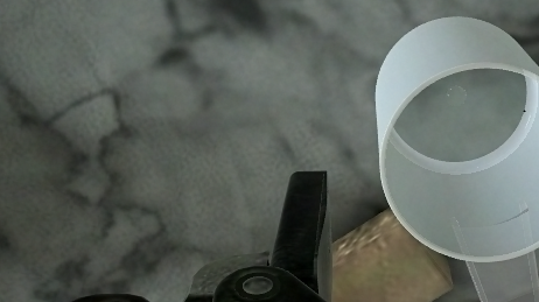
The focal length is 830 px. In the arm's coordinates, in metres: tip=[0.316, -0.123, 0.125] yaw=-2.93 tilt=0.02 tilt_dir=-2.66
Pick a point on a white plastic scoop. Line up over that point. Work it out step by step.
White plastic scoop: at (516, 177)
Where the gripper would land: (477, 91)
Gap right in the picture ≈ 0.008 m
Gap up in the picture ≈ -0.020 m
Picture right, in the arm's axes = (cos(yaw), sin(yaw)) = (cos(-2.93), sin(-2.93)) = (-0.978, -0.210)
Picture up, in the arm's axes = (-sin(yaw), cos(yaw)) = (0.210, -0.978)
Move = gap right × picture right + gap up × picture up = 0.008 × (-0.978, -0.210) + (-0.020) × (0.210, -0.978) = (-0.012, 0.018) m
Goal = tip + move = (0.316, -0.123) + (-0.012, 0.018) = (0.304, -0.105) m
Length of the move = √((-0.012)² + 0.018²) = 0.022 m
Lined up to begin with (within 0.02 m)? 0.022 ≥ 0.02, so no
